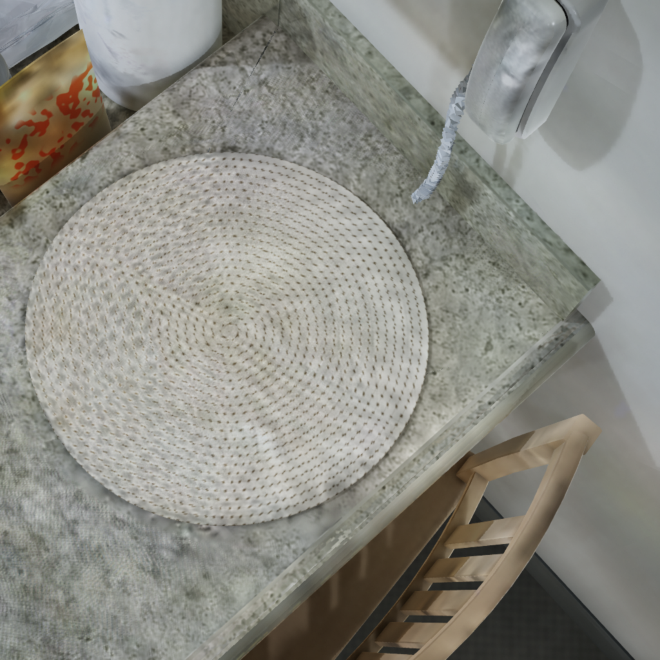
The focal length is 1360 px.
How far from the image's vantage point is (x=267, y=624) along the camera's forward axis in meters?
1.321

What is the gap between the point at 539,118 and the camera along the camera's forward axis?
3.745 ft

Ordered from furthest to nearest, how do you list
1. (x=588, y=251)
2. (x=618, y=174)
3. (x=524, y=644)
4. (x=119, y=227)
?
(x=524, y=644), (x=119, y=227), (x=588, y=251), (x=618, y=174)

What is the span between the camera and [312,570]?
1335 mm

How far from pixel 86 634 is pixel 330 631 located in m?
0.397

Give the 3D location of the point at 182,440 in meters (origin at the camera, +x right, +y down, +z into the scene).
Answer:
(-0.147, 0.111, 1.357)

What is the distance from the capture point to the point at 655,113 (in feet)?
3.473

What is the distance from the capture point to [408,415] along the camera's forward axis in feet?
4.532

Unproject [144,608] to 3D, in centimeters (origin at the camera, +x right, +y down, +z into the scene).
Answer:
(-18.0, 27.0, 131.3)

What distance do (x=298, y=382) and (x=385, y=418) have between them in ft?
0.314

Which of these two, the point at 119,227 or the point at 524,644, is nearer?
the point at 119,227

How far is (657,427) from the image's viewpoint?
1.472 m

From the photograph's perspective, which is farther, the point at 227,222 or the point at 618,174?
the point at 227,222

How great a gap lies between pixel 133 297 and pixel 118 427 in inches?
5.36

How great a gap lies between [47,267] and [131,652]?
398mm

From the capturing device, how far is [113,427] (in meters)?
1.356

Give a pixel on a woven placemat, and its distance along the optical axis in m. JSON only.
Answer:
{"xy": [195, 339], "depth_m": 1.387}

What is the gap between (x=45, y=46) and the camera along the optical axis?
62.84 inches
